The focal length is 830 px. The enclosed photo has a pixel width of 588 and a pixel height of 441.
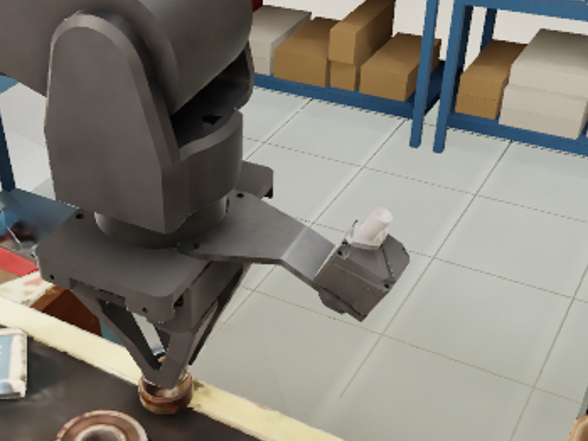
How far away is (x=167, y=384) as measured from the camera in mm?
401

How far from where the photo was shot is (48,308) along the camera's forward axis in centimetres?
66.9

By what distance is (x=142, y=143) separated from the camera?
0.29 meters

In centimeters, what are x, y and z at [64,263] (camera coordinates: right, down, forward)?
(-9.2, 1.7, 32.4)

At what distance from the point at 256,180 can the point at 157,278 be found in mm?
80

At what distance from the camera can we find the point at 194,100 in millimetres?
332

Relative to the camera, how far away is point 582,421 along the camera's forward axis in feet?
1.20

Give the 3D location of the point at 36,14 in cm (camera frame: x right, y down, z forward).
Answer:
(-9.2, -7.3, 28.9)

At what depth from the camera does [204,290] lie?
1.121 ft

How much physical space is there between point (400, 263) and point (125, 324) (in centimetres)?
13.5

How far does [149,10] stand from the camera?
27.0cm

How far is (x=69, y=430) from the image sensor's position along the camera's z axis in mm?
396

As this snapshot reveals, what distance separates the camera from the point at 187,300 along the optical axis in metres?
0.33

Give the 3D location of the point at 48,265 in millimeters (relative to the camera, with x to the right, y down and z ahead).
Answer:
(-100, 18, 327)
